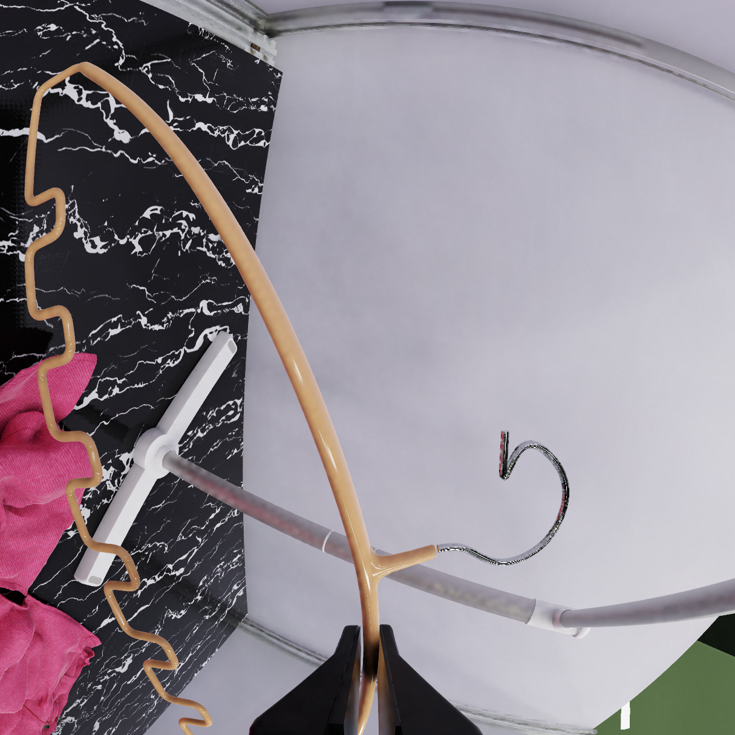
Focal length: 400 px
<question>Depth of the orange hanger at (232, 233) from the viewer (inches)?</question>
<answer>Approx. 4.2 in</answer>
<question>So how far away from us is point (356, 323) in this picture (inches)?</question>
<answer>Approx. 20.8 in</answer>
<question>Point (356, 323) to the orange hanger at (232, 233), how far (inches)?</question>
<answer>Approx. 16.6 in</answer>
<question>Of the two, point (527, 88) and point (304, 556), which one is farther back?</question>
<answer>Point (304, 556)</answer>
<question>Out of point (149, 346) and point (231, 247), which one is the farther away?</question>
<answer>Point (149, 346)</answer>
